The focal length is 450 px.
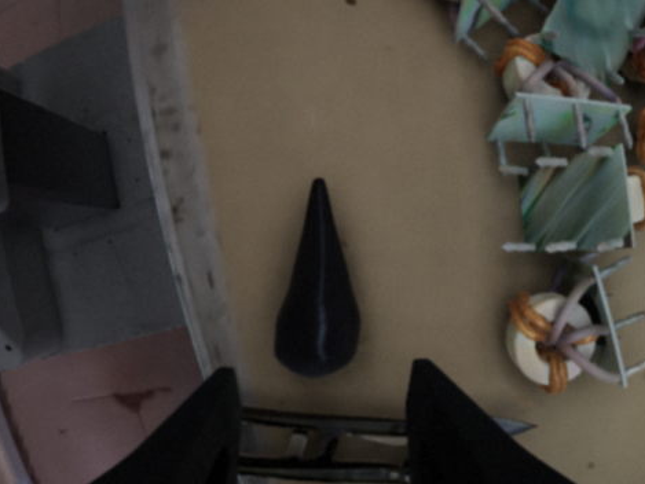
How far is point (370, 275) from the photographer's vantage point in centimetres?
12.6

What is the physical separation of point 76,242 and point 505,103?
25.60 inches

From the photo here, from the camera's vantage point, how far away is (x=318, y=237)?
11.7 centimetres

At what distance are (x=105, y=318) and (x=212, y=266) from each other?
1.890ft

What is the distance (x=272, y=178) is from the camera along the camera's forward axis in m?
0.126

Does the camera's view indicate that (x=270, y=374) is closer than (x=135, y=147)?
Yes

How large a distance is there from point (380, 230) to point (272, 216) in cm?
3.0

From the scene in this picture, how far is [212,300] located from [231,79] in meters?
0.065

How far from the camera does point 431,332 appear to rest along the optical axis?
126 mm

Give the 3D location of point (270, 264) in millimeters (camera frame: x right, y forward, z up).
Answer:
(-15, 126, -6)

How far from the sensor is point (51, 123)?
45.7cm

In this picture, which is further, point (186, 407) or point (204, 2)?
point (204, 2)

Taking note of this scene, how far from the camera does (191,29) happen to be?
0.413ft

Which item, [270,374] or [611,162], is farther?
[270,374]

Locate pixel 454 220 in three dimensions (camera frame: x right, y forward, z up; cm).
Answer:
(3.8, 12.6, 0.6)

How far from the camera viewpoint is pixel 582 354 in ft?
0.358

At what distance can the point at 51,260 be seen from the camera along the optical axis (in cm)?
61.2

